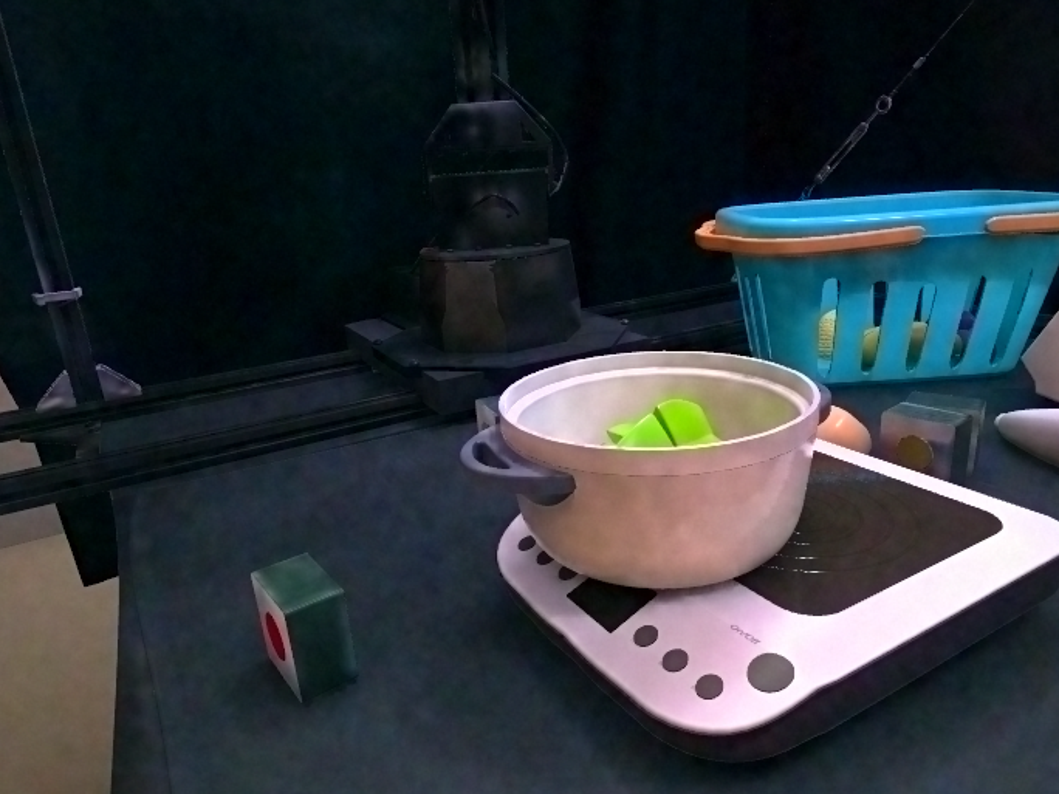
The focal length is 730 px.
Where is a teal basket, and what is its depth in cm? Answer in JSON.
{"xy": [935, 242], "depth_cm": 48.9}
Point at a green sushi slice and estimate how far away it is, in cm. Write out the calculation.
Pixel: (307, 650)
Edge pixels: (291, 557), (321, 694)
Size in pixels = sqrt((321 - 291)^2 + (694 - 557)^2) = 140 px
Actual size: about 5.2 cm
Depth = focal length * actual size / size in pixels = 730 * 5.2 / 140 = 27.1 cm
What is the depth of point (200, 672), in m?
0.28
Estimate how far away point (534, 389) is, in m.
0.31
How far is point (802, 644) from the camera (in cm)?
21.6
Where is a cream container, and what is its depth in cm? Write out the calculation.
Pixel: (565, 471)
Edge pixels: (461, 469), (809, 469)
Size in pixels = 809 - 461 = 348 px
Actual size: about 11.5 cm
Depth = focal length * actual size / size in pixels = 730 * 11.5 / 348 = 24.1 cm
